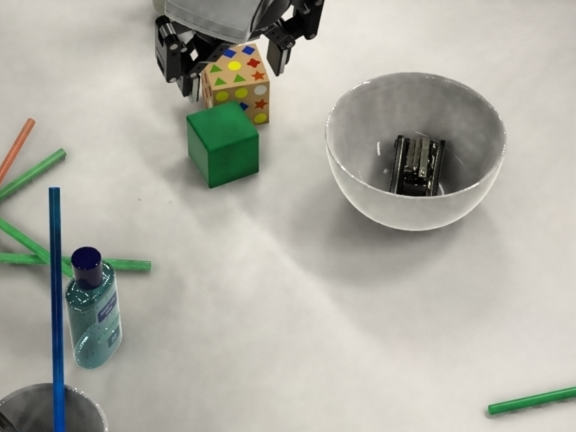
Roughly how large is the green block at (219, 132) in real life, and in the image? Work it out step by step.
Actual span ~ 6.9 cm
Opposite edges: (211, 107), (235, 180)
Span in pixels = sqrt((235 - 211)**2 + (180 - 107)**2) = 77 px
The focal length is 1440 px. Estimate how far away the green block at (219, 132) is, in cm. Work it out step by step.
Distance from the camera = focal length * actual span / span in pixels = 1440 * 6.9 / 77 = 129.0 cm
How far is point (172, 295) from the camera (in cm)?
121.7
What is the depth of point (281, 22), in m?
1.200
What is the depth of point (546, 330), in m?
1.187
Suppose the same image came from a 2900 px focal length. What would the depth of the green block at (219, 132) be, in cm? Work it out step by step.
Distance from the camera = focal length * actual span / span in pixels = 2900 * 6.9 / 77 = 259.9 cm
